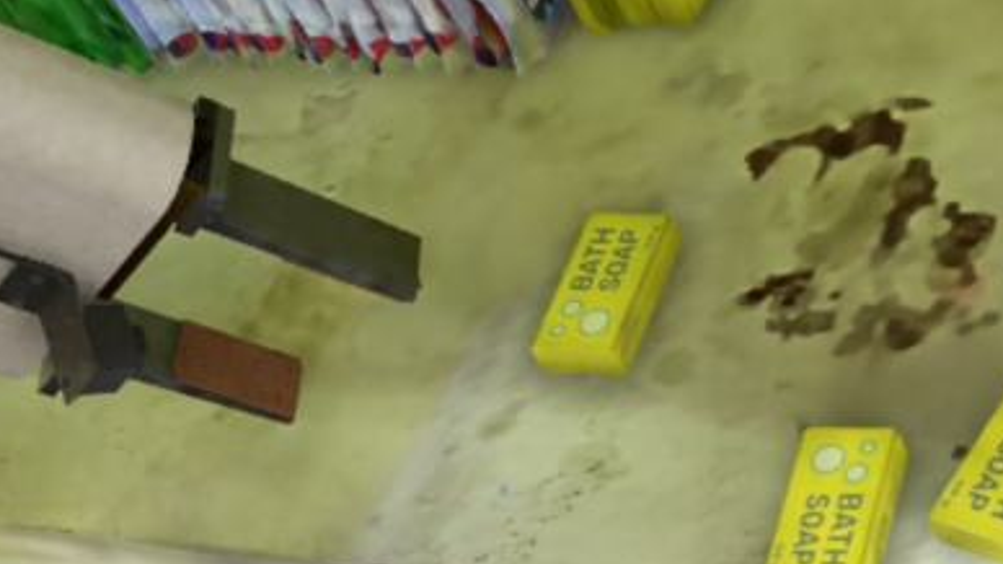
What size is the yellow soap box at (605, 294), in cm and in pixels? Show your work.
Actual size ≈ 7.0 cm
Edge pixels: (573, 372), (640, 214)
Size in the image = √((640 − 573)² + (372 − 214)²) = 172 px
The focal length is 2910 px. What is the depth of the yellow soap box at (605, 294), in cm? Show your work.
Distance from the camera = focal length × actual size / size in the image = 2910 × 7.0 / 172 = 118.4 cm
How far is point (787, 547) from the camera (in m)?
1.006
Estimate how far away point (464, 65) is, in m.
1.239
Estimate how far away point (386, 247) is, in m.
1.004
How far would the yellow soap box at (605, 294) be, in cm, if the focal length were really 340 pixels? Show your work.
Distance from the camera = focal length × actual size / size in the image = 340 × 7.0 / 172 = 13.8 cm
